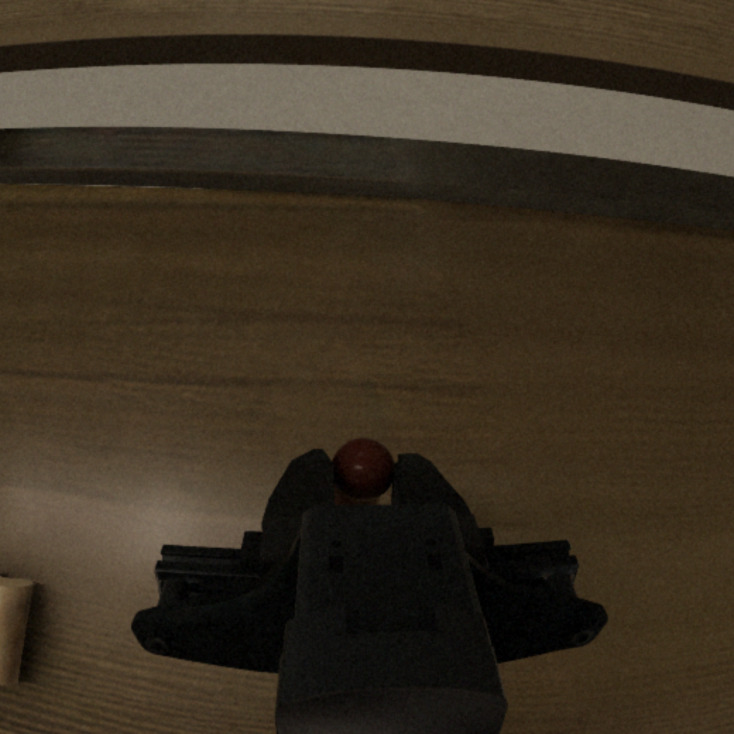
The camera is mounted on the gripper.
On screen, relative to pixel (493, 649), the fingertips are higher.
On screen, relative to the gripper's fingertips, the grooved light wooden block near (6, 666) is lower.
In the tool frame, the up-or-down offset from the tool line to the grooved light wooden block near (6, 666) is 12 centimeters down.
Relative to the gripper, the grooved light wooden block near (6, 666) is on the left.
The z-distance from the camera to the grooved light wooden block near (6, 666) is 22 centimeters.
